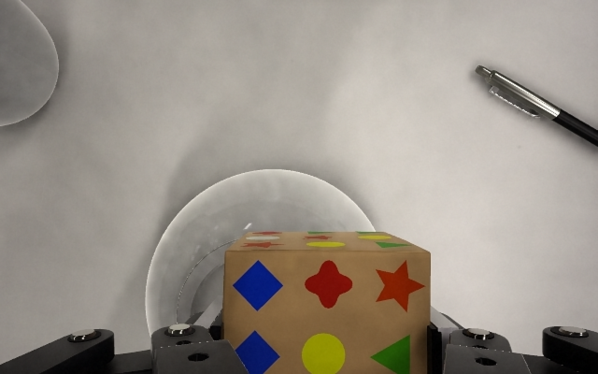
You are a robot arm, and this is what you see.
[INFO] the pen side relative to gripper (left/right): right
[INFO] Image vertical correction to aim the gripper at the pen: up
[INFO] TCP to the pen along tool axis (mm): 117
